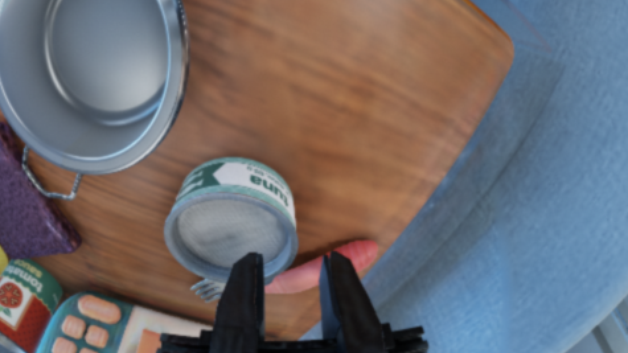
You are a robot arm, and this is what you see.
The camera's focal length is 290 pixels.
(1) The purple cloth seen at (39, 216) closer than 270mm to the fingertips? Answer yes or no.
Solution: Yes
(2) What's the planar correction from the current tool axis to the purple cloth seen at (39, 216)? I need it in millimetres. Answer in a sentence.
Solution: The alignment correction needed for the purple cloth seen at (39, 216) in the tool frame is 174mm to the left and 11mm down.
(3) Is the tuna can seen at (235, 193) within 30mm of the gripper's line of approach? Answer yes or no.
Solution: No
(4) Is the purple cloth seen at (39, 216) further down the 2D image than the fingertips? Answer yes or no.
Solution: No.
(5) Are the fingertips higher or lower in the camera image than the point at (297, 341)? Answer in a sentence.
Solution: In the camera image, the fingertips appear higher than the point at (297, 341).
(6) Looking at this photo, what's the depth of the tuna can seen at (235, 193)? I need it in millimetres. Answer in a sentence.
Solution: In camera coordinates, the tuna can seen at (235, 193) has a depth of 119mm.
